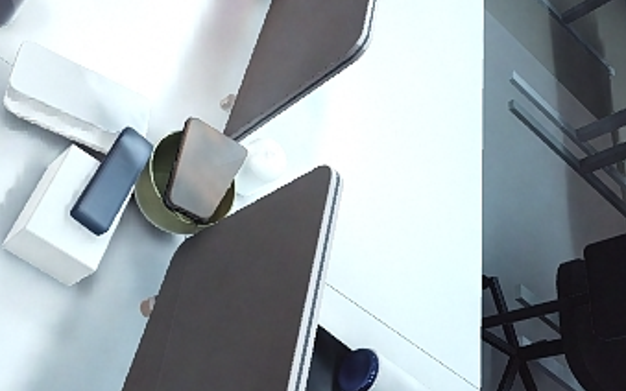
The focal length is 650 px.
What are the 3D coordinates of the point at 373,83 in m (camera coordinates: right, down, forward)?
(0.135, -0.254, 1.483)

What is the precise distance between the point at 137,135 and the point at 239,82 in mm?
363

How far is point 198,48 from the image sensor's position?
3.698 ft

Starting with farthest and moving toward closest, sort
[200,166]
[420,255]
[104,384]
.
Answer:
[420,255] > [200,166] > [104,384]

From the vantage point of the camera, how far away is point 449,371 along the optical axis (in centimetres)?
129.2

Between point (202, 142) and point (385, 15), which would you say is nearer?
point (202, 142)

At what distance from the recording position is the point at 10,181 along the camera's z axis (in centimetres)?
79.8

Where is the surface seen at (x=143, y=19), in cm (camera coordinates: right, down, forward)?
(-28.8, -29.9, 105.8)

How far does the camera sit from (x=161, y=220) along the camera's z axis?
2.866 ft

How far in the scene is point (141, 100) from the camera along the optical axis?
0.90 meters

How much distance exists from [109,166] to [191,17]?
454mm

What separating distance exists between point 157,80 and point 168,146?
0.491 feet

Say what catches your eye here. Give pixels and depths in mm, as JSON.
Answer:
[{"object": "white flask", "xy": [362, 380], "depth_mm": 1024}]

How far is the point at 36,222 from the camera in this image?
0.73m

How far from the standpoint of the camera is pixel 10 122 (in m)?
0.82

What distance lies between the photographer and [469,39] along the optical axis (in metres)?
1.93

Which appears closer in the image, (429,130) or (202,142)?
(202,142)

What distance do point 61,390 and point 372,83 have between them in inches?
37.88
